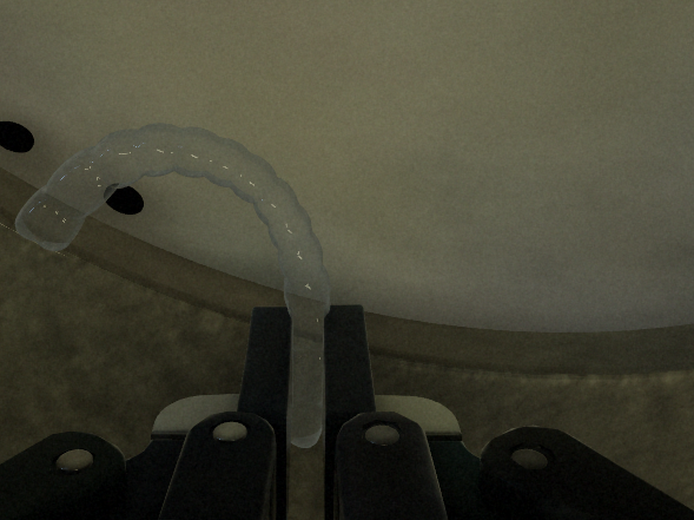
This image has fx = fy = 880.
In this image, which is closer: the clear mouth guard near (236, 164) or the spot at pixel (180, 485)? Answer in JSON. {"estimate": "spot at pixel (180, 485)"}
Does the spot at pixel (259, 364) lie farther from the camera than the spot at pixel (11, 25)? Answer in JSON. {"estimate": false}
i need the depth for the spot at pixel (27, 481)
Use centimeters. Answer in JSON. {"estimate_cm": 10}
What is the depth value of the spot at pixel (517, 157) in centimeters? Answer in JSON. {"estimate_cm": 27}
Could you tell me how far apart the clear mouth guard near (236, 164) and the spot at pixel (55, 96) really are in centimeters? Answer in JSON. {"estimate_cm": 12}
